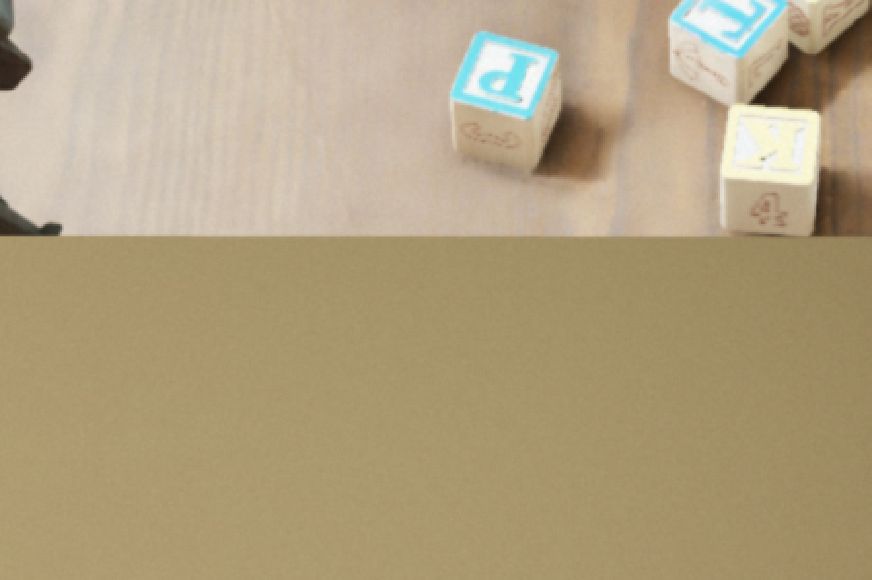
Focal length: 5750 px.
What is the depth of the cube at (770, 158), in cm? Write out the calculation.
True size ≈ 4.2 cm
Edges: (765, 233), (775, 107)
Apparent size = sqrt((775 - 765)^2 + (233 - 107)^2) = 126 px
Distance = focal length * true size / apparent size = 5750 * 4.2 / 126 = 191.7 cm
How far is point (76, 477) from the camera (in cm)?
104.9
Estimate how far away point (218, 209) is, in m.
1.926
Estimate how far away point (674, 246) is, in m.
0.975
